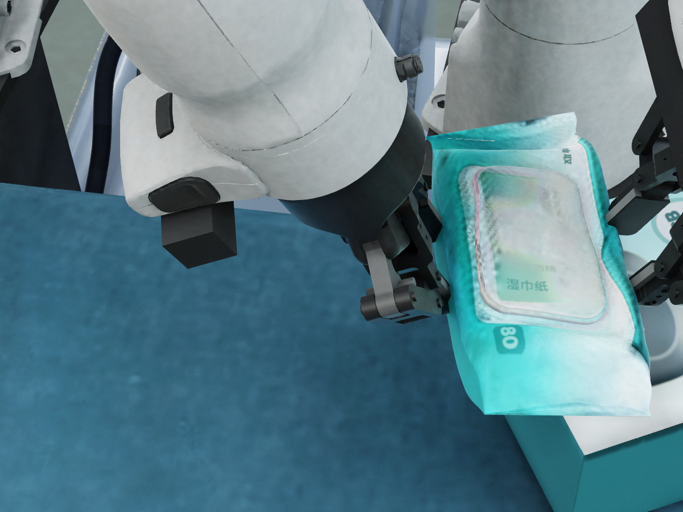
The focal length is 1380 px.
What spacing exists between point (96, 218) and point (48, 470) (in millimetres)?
207

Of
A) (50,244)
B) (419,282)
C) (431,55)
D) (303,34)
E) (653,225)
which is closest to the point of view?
(303,34)

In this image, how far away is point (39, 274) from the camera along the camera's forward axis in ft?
3.16

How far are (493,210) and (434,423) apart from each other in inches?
7.41

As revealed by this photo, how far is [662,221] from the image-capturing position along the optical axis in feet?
2.78

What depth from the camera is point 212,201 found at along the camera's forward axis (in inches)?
23.76

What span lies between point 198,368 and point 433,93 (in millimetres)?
287

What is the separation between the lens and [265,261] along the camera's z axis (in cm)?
96.3

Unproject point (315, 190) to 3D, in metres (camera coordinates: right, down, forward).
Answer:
(-0.011, -0.028, 0.586)

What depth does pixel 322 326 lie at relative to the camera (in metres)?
0.93

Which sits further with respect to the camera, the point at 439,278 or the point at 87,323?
the point at 87,323

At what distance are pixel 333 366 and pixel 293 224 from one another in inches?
4.98

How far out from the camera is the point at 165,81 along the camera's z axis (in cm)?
51.9

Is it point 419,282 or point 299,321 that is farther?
point 299,321

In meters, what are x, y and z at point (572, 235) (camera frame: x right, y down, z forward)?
(0.124, -0.011, 0.742)

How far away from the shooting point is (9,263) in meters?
0.97

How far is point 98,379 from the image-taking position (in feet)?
2.97

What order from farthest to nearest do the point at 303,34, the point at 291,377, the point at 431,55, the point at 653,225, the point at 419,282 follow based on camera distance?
the point at 431,55
the point at 291,377
the point at 653,225
the point at 419,282
the point at 303,34

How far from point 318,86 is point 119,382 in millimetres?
416

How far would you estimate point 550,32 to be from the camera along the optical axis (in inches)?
34.35

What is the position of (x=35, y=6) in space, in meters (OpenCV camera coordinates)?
(-0.247, -0.202, 1.118)

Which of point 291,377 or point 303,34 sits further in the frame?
point 291,377

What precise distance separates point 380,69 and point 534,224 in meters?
0.20
